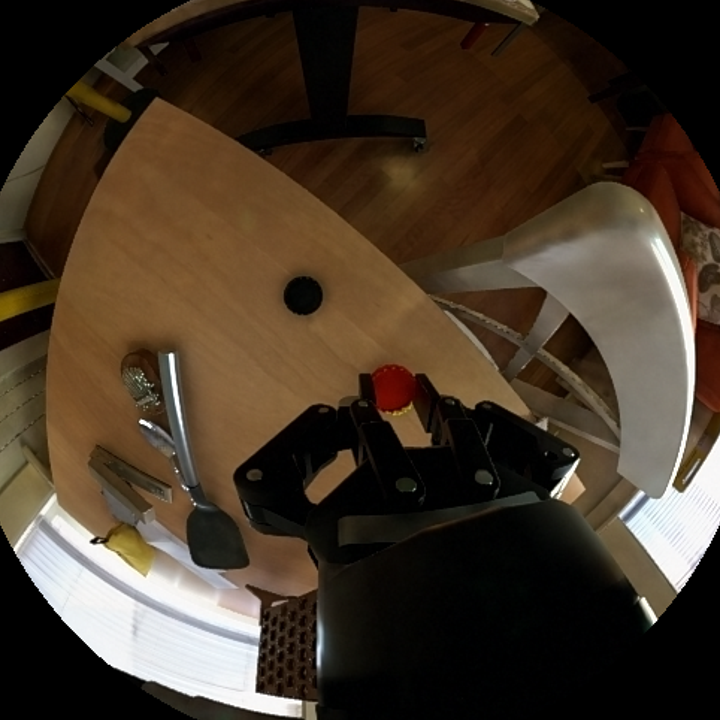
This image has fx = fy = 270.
(1) How far is the spot at (474, 275) from where the picture was taken?
a. 0.119 m
b. 0.215 m
c. 0.066 m
d. 0.391 m
Solution: b. 0.215 m
(2) Where along the depth axis is the spatula near (203, 535), counting from the camera?
a. 0.287 m
b. 0.508 m
Solution: a. 0.287 m
(3) Tell me how far it is between the stapler near (132, 501) and the red disc near (393, 398).
a. 0.048 m
b. 0.181 m
c. 0.093 m
d. 0.353 m
Solution: d. 0.353 m
(4) I want to know how far the brown rounded gadget near (136, 377) is from the camera.
a. 0.907 m
b. 0.334 m
c. 0.203 m
d. 0.551 m
Solution: c. 0.203 m
(5) Depth ordering question: the spot at (180, 390) in front of the red disc near (393, 398) relative to the camera?
a. Yes
b. No
Solution: b. No
